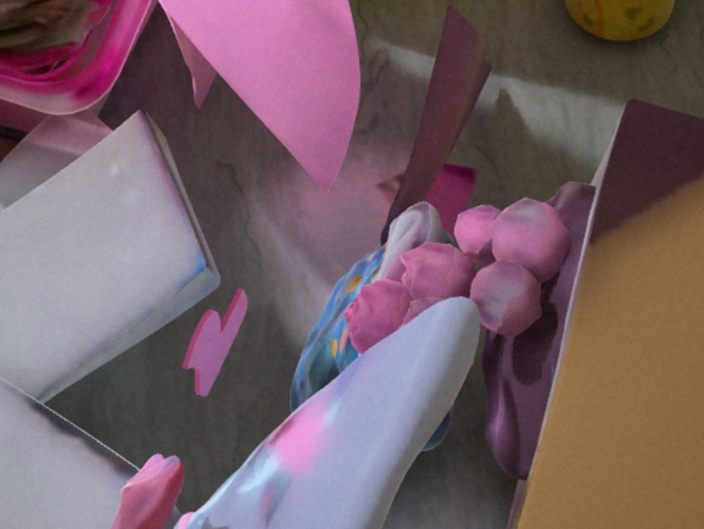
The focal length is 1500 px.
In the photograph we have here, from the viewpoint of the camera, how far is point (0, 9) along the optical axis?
63.4 cm

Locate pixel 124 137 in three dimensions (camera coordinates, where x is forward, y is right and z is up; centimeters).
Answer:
(55.7, -8.4, 4.7)

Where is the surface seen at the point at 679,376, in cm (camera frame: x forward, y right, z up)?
(43.0, 9.4, -3.2)

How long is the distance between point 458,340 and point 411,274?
64 mm

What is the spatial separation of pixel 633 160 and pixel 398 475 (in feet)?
0.424

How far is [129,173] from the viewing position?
553 mm

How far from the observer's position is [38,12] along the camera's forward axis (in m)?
0.628

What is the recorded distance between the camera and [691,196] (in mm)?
458

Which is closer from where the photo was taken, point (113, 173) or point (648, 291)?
point (648, 291)

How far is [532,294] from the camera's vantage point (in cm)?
46.4

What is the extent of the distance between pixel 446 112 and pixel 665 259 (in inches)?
5.54

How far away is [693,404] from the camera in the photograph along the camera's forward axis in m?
0.425

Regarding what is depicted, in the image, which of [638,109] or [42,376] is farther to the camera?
[42,376]

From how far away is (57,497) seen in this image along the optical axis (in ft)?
1.673

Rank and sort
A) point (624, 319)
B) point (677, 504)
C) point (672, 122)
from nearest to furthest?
point (677, 504), point (624, 319), point (672, 122)

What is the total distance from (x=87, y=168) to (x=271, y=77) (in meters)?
0.087

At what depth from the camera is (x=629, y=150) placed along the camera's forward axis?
467 mm

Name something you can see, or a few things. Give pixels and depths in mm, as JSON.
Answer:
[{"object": "pink paper sheet", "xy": [279, 14], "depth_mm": 495}]
